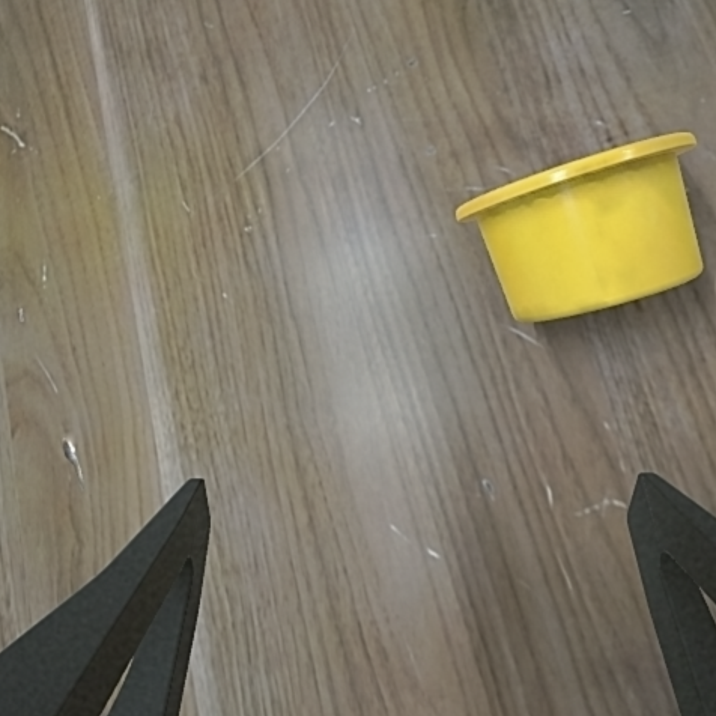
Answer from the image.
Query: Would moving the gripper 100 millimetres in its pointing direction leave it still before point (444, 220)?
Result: Yes.
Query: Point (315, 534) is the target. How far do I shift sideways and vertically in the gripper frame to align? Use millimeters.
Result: Left: 32 millimetres and down: 131 millimetres.
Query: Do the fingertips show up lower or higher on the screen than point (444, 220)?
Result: Lower.
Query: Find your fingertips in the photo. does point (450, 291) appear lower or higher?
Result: Higher.
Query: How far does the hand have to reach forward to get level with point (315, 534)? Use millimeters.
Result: Roughly 96 millimetres.
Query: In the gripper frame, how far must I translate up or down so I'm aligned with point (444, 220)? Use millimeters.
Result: Down: 18 millimetres.
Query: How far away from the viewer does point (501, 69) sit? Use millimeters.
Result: Roughly 303 millimetres.
